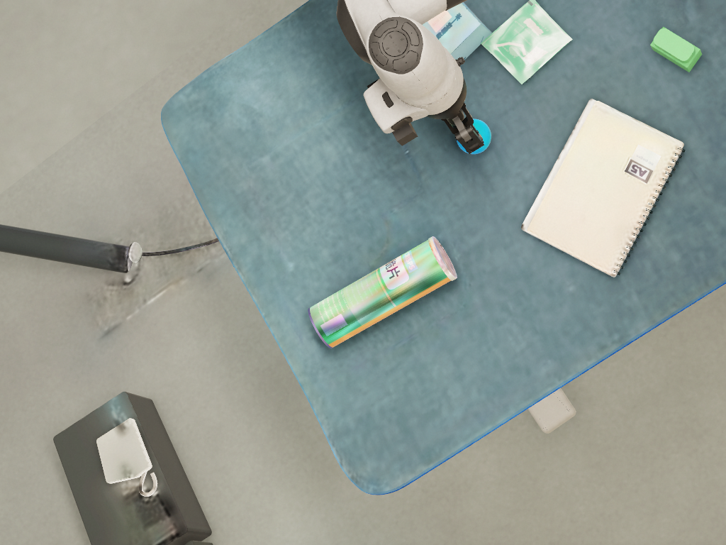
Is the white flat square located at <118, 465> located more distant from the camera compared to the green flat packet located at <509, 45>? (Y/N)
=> Y
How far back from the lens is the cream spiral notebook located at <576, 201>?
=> 2.56 metres
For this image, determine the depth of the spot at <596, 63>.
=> 2.60 metres
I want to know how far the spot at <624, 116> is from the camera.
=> 2.56 metres
